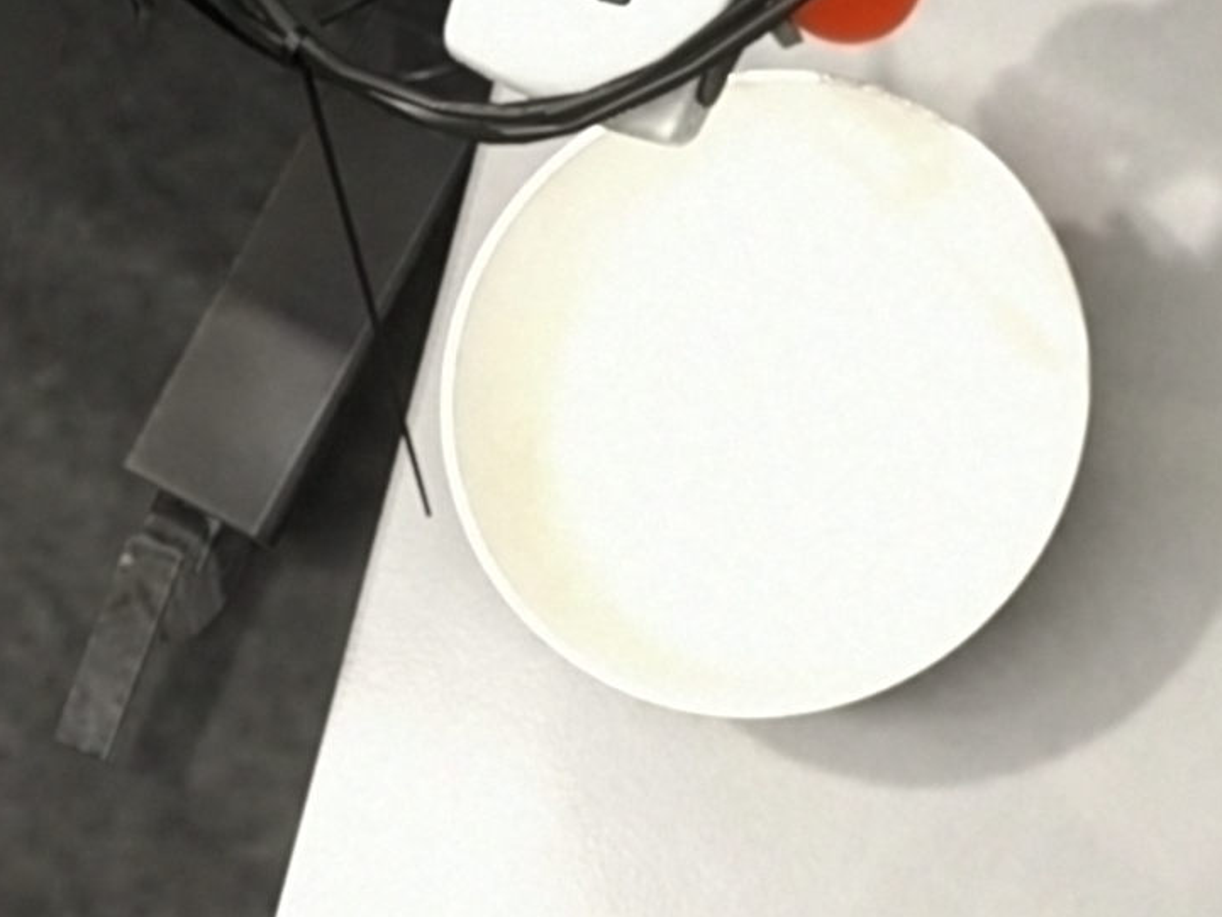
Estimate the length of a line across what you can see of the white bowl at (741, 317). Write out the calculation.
Physical size ≈ 17.7 cm
Opposite edges: (459, 514), (1074, 281)
Size in pixels = √((1074 - 459)² + (514 - 281)²) = 658 px
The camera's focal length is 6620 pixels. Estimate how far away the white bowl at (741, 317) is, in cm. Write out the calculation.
Distance = focal length × physical size / size in pixels = 6620 × 17.7 / 658 = 178.1 cm
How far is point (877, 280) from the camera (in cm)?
182.8
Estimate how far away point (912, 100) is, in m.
1.771
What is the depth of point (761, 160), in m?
1.818
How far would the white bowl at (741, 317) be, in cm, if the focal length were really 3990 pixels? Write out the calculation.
Distance = focal length × physical size / size in pixels = 3990 × 17.7 / 658 = 107.3 cm
